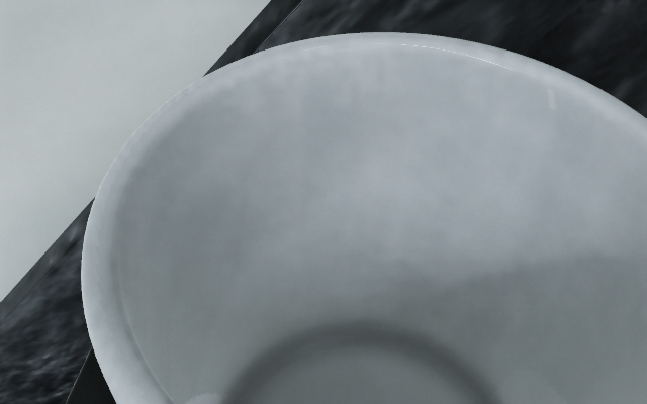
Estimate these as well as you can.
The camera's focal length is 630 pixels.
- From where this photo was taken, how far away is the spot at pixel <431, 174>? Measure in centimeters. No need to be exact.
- I'd say 12 centimeters.
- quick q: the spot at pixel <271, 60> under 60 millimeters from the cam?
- No.
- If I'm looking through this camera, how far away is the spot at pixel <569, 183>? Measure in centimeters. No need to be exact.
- It's 10 centimeters away.
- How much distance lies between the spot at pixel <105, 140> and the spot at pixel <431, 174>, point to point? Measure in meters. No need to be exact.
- The distance is about 0.17 meters.
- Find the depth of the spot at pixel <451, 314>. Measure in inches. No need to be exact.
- Roughly 6 inches from the viewpoint.
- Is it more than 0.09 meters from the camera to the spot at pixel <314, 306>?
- Yes.
